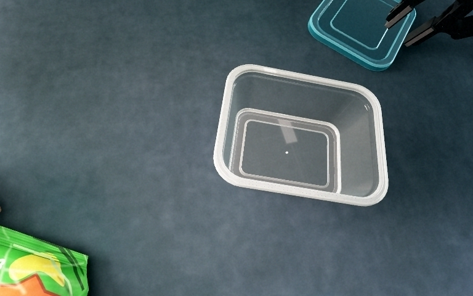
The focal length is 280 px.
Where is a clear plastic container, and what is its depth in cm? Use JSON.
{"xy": [278, 131], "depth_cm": 29.5}
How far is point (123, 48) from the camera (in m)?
0.314
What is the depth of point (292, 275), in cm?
24.4
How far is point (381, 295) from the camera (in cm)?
24.7
